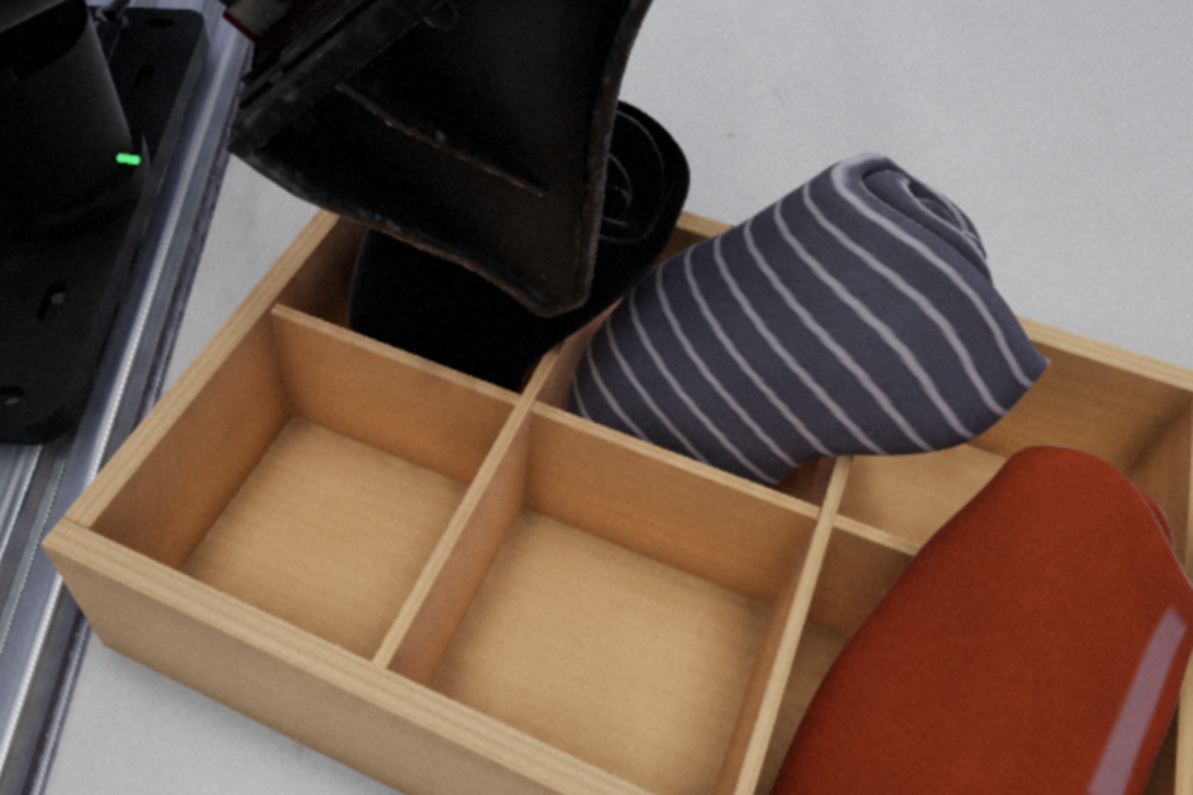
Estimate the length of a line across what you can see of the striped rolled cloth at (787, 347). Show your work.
True span ≈ 6.2 cm
Endpoints: (721, 232), (848, 454)
Apparent span = √((848 - 721)² + (454 - 232)²) = 256 px
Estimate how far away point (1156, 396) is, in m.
0.259
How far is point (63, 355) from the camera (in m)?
0.301
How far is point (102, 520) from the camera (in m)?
0.230
